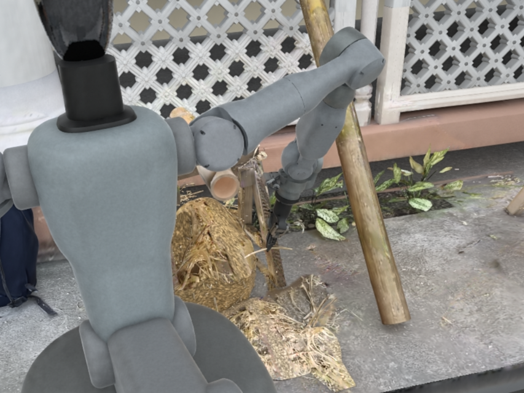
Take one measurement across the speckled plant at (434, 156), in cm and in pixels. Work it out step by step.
Real size: about 16.1 cm
Opposite edges: (415, 170), (449, 147)
Size in pixels = sqrt((449 - 415)^2 + (170 - 147)^2) = 41 px
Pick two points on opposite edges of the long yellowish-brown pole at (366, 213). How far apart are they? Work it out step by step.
Real size: about 8.3 cm
Opposite edges: (353, 217), (380, 210)
Size in pixels = sqrt((380 - 353)^2 + (217 - 210)^2) = 28 px
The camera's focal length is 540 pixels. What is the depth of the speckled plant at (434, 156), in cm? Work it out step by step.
Distance = focal length * real size / size in pixels = 540 * 16.1 / 41 = 212.0 cm
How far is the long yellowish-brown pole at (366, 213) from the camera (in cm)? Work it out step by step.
Distance = focal length * real size / size in pixels = 540 * 8.3 / 28 = 160.1 cm
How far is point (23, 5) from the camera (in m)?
1.719
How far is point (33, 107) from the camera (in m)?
1.831
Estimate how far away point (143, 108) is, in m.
1.000
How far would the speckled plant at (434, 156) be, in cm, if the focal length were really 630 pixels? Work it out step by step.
Distance = focal length * real size / size in pixels = 630 * 16.1 / 41 = 247.4 cm
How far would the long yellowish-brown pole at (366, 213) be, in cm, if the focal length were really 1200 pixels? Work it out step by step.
Distance = focal length * real size / size in pixels = 1200 * 8.3 / 28 = 355.7 cm
